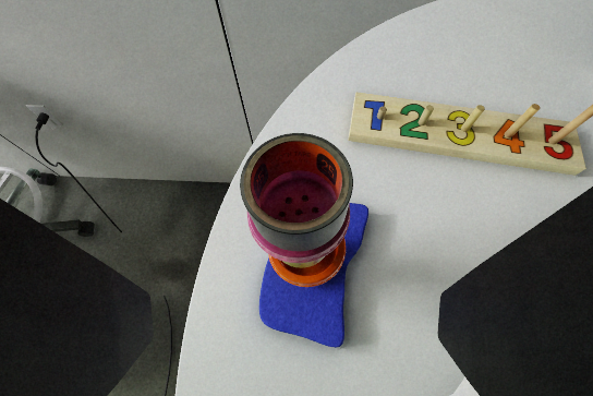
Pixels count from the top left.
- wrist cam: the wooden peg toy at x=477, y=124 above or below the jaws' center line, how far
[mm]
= 62 up
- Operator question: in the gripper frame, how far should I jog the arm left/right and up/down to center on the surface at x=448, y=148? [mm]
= 140 right; 38 up
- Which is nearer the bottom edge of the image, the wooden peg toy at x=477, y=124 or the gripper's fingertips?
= The gripper's fingertips.
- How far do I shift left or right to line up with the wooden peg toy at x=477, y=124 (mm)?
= 174 right
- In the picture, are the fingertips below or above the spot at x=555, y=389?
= Above.
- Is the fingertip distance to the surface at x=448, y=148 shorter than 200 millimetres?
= No.
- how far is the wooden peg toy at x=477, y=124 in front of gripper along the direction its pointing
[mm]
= 242
